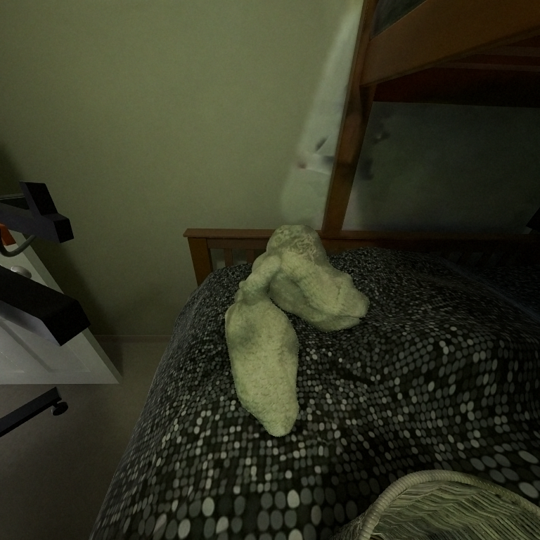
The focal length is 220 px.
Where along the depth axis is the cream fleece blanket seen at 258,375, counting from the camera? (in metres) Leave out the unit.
0.495
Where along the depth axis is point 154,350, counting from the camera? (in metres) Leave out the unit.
1.475
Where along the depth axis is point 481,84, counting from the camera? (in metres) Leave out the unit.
0.643
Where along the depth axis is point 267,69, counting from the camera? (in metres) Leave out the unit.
0.718
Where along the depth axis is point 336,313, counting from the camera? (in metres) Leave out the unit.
0.617
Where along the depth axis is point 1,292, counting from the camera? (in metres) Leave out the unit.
0.135
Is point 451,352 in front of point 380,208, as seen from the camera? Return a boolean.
True
